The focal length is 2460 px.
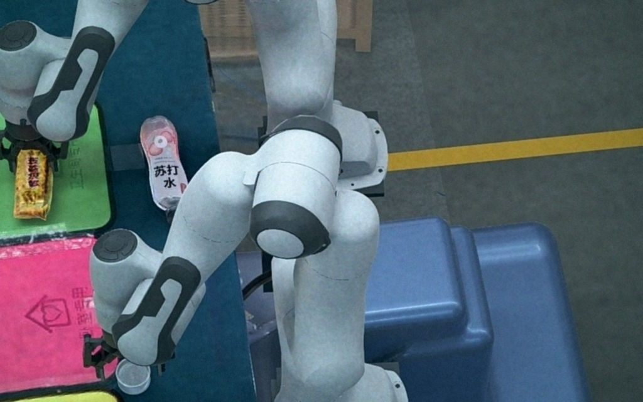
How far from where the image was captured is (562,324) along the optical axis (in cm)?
452.6

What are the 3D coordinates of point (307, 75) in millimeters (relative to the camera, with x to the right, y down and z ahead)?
(-22, -200, 3907)

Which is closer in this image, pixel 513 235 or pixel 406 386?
pixel 406 386

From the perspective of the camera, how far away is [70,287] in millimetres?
4143

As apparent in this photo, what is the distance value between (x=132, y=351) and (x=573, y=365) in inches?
42.76

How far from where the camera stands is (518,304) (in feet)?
14.911

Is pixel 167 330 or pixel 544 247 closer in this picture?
pixel 167 330

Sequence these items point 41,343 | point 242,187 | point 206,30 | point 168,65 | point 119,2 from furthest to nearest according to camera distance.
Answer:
1. point 206,30
2. point 168,65
3. point 41,343
4. point 119,2
5. point 242,187

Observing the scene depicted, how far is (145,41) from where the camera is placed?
4.415 metres

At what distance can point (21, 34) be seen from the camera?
396.4 cm

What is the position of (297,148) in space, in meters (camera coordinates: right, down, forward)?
(-0.034, -0.074, 3.449)

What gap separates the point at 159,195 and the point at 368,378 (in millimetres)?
513

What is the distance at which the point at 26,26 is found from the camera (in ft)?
13.038

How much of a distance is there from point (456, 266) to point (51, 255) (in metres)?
0.688

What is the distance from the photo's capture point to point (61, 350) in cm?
408.1

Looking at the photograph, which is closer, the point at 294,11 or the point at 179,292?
the point at 179,292

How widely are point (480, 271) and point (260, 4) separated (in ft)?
2.306

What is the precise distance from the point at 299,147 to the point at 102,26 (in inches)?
20.30

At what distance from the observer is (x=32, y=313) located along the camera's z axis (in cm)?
411.7

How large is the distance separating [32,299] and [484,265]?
35.97 inches

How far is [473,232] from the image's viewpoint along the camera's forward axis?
4.620 meters

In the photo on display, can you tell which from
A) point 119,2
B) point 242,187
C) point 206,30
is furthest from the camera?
point 206,30

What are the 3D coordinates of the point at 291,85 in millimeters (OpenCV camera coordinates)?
(-48, -184, 3905)
